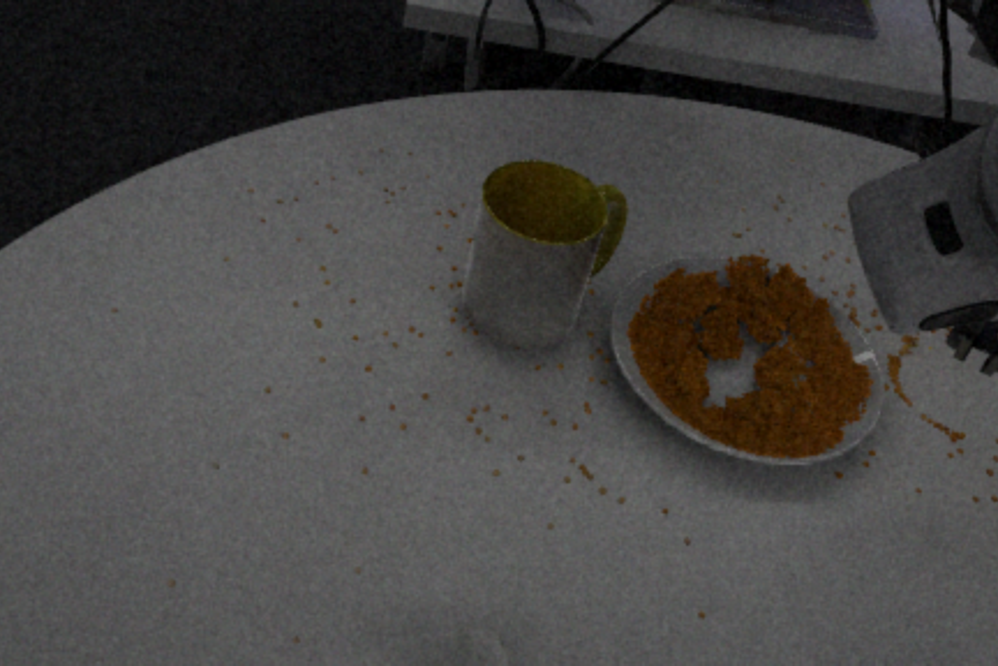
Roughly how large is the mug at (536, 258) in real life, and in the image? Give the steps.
Physical size ~ 12.2 cm
Endpoints: (508, 344), (567, 166)
Size in pixels = sqrt((567 - 508)**2 + (344 - 166)**2) = 188 px
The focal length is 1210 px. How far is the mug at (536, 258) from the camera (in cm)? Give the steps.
Distance = focal length * physical size / size in pixels = 1210 * 12.2 / 188 = 78.5 cm
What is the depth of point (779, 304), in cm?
85.8
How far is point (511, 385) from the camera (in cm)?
78.1
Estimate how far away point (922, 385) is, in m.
0.847
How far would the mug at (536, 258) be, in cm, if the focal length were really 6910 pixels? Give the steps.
Distance = focal length * physical size / size in pixels = 6910 * 12.2 / 188 = 448.4 cm
